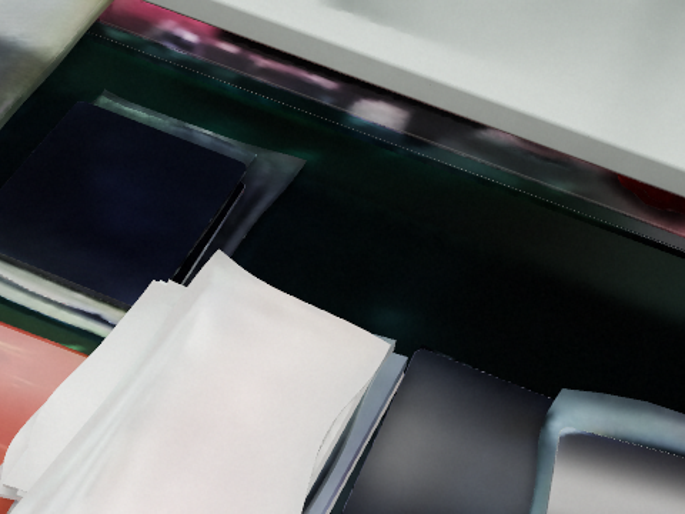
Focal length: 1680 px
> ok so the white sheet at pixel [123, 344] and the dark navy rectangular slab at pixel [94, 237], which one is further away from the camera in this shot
the dark navy rectangular slab
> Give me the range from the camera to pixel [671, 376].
1.67 m
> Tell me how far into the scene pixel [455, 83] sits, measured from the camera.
1.16 m
